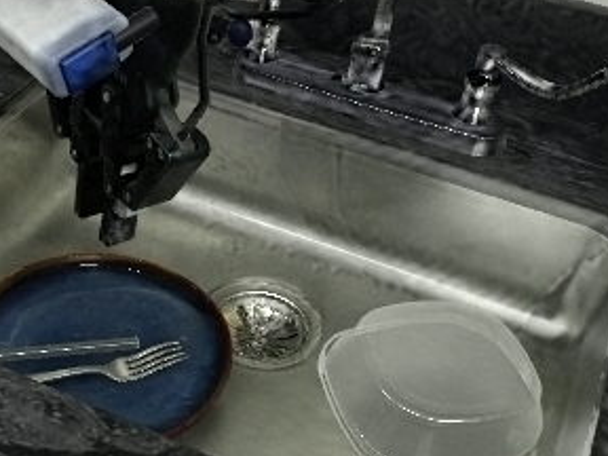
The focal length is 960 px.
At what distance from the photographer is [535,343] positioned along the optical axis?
0.887m

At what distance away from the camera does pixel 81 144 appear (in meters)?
0.545

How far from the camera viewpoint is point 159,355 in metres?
0.777

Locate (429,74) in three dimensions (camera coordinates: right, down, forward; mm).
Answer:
(117, -145, 968)

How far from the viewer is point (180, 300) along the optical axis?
841 millimetres

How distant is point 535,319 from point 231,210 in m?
0.302

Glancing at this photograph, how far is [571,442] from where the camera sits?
28.32 inches

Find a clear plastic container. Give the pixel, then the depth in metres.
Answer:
[412, 372], 0.776 metres

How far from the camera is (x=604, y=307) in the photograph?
838mm

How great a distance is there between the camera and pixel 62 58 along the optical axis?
37.5 cm

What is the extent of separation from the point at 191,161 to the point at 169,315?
1.165ft

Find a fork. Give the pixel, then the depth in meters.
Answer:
[121,370], 0.765 meters

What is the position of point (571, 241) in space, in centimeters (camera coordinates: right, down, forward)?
(22.3, 1.4, 86.2)

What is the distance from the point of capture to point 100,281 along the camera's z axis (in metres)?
0.844
